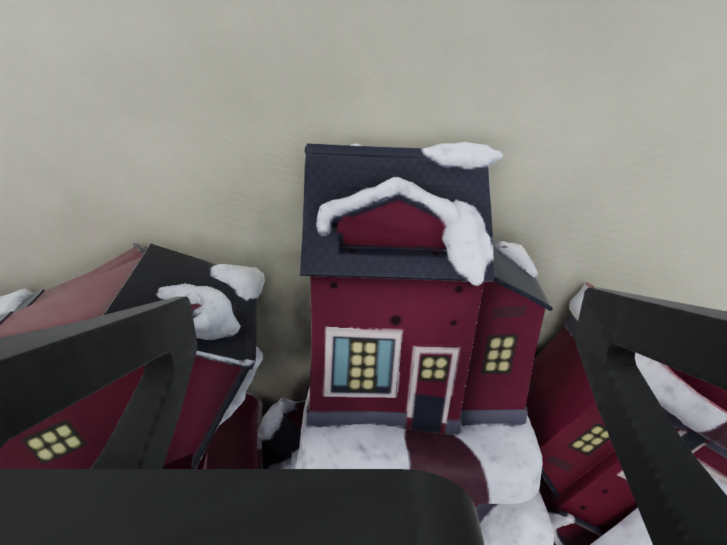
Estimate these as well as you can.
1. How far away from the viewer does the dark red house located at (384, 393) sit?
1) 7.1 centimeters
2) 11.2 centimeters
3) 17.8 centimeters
3)
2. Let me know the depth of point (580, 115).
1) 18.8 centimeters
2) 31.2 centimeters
1)
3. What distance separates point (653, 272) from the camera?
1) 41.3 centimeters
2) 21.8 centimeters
2)
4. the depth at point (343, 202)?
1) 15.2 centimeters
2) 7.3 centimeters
1)
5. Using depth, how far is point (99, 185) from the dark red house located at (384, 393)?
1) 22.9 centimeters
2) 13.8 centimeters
2)
